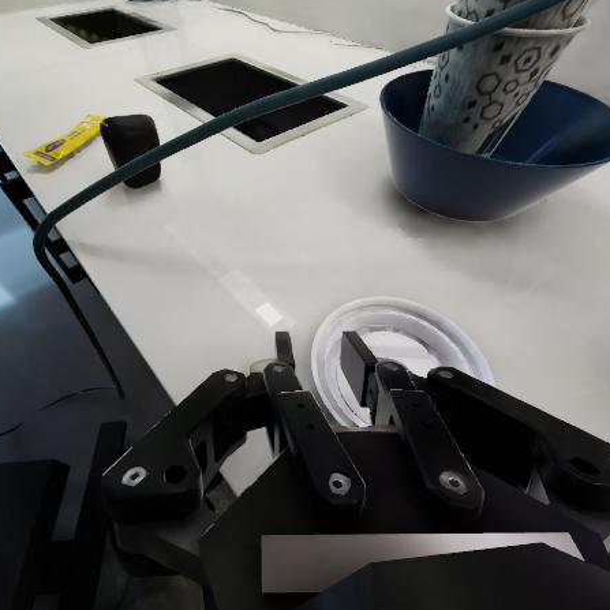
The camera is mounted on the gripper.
distance from camera to point (558, 390) (m)? Format: JSON
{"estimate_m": 0.200}
Need depth of the dark blue bowl near (553, 145) from the camera. In m, please. Format: JSON
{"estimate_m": 0.306}
Which one is more distant from the lens: point (146, 494) or the yellow packet near (81, 134)? Format: JSON
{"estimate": "yellow packet near (81, 134)"}
